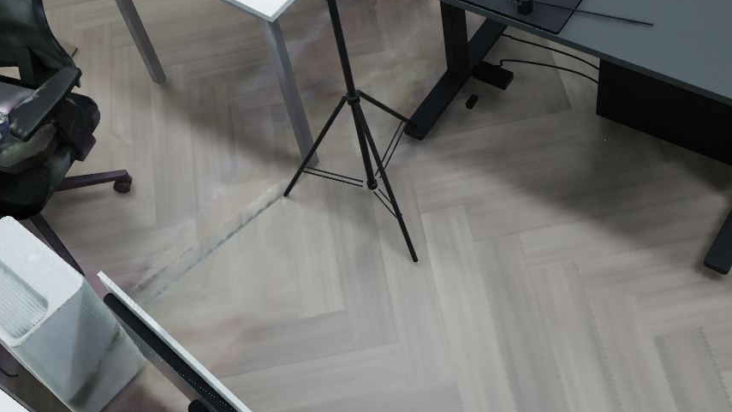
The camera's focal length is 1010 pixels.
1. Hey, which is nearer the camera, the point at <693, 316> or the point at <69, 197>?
The point at <693, 316> is closer to the camera.
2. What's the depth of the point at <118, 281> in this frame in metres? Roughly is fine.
Looks like 3.2 metres.
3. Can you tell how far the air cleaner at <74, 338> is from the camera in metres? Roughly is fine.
Estimated at 2.7 metres.
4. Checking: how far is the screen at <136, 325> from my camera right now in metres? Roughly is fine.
Depth: 2.5 metres.
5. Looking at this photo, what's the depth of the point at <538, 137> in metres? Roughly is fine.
Close to 3.3 metres.
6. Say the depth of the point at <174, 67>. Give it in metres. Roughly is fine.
About 3.7 metres.
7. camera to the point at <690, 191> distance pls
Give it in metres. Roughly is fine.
Around 3.1 metres.
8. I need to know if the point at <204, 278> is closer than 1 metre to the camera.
No.
